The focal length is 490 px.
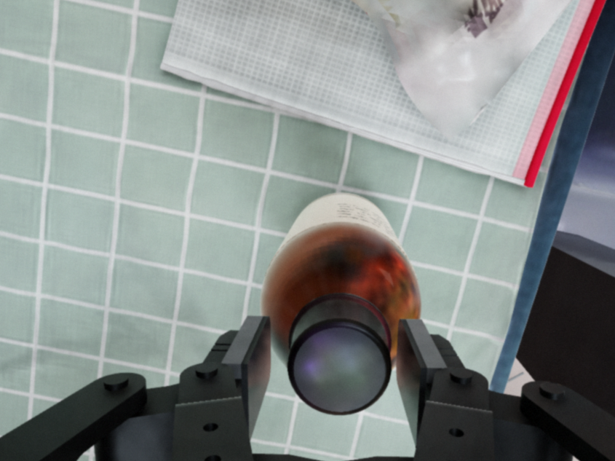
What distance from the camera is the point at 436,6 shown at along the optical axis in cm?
25.1

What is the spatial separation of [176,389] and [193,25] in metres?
0.250

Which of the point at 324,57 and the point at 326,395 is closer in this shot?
the point at 326,395

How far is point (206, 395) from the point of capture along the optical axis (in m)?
0.102

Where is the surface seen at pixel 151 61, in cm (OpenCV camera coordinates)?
(-9.7, -10.5, 31.0)

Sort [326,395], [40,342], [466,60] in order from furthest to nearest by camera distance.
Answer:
[40,342], [466,60], [326,395]

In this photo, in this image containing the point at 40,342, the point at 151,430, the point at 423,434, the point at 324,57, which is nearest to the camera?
the point at 423,434

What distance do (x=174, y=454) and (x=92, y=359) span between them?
31.1 centimetres

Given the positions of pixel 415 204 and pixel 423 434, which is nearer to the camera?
pixel 423 434

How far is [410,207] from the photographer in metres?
0.317

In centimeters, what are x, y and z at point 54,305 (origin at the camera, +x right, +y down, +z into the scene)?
(-17.6, 5.2, 34.5)

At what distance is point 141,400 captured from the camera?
0.345 ft

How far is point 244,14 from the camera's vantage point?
300 millimetres

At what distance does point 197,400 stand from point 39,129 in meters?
0.286

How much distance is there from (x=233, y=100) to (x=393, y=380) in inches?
8.61

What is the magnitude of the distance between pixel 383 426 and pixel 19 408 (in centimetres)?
26.7

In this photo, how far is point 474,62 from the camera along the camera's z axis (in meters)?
0.274

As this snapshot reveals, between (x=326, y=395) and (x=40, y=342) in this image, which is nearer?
(x=326, y=395)

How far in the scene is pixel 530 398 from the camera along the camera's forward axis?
0.099 metres

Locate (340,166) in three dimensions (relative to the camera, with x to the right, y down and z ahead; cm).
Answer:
(2.2, -4.1, 31.5)

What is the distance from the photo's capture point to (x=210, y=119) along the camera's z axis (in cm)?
31.4

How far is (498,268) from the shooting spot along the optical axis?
0.320 meters

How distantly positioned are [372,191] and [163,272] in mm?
152
